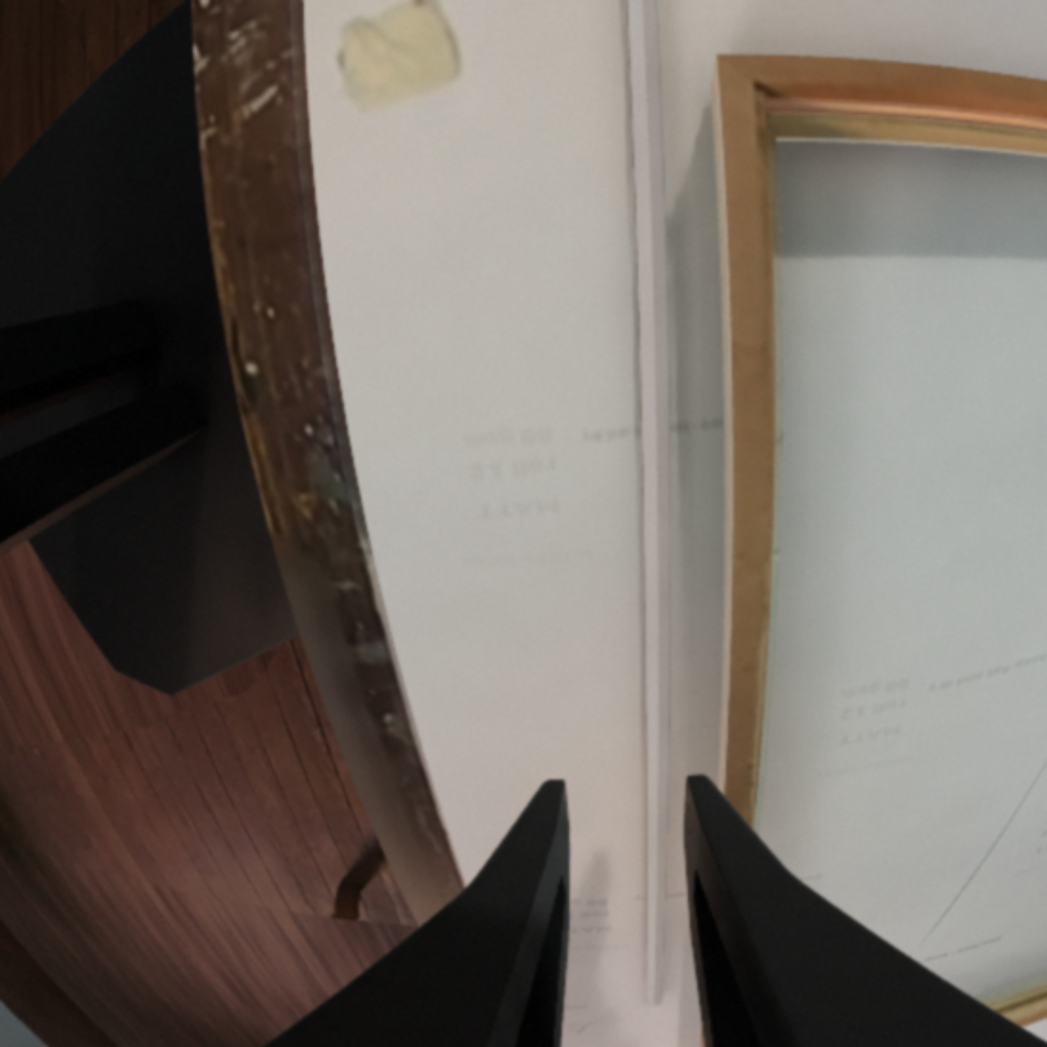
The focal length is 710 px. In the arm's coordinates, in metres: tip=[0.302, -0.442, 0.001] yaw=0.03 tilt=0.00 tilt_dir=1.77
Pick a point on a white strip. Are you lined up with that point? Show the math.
White strip: at (656, 885)
Going straight down, the gripper lands at: (620, 651)
Gap right in the image ~ 0.008 m
Gap up in the image ~ -0.075 m
Image right, in the arm's axes = (cos(yaw), sin(yaw)) = (cos(0.03), sin(0.03)) = (1.000, 0.030)
Image up, in the arm's axes = (-sin(yaw), cos(yaw)) = (-0.030, 1.000)
Move = gap right * image right + gap up * image up = 0.008 * (1.000, 0.030) + (-0.075) * (-0.030, 1.000) = (0.010, -0.075) m
Goal = tip + move = (0.302, -0.442) + (0.010, -0.075) = (0.312, -0.517) m
Length of the move = sqrt(0.010**2 + (-0.075)**2) = 0.076 m
Lined up (within 0.02 m)? 0.076 >= 0.02, so no
